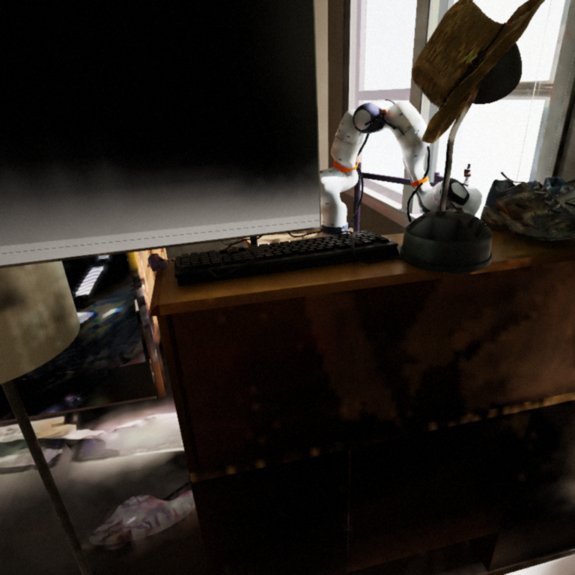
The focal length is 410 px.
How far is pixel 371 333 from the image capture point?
0.840 metres

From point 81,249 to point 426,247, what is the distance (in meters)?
0.572

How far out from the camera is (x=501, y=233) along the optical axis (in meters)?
0.942

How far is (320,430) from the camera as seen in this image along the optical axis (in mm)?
920

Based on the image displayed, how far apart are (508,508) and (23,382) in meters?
2.110

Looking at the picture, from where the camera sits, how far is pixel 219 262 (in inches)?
30.77

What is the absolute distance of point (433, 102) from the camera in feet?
2.755

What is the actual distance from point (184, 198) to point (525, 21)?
23.98 inches

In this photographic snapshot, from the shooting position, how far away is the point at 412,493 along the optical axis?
1.093 meters

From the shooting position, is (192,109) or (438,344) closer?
(192,109)

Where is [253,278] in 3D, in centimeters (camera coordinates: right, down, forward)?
(-6.3, -1.6, 75.9)

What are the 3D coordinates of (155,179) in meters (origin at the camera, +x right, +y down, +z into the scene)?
(-0.180, -0.147, 0.557)

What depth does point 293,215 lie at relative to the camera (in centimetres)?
61.8

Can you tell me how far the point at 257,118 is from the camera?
0.555m

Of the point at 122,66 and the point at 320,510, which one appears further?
the point at 320,510

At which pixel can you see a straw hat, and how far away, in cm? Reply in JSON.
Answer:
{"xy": [463, 55], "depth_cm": 72.9}

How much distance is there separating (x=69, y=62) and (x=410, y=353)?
0.779 metres

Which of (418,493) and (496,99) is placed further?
(418,493)

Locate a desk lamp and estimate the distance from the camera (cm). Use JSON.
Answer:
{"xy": [433, 247], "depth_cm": 74.3}
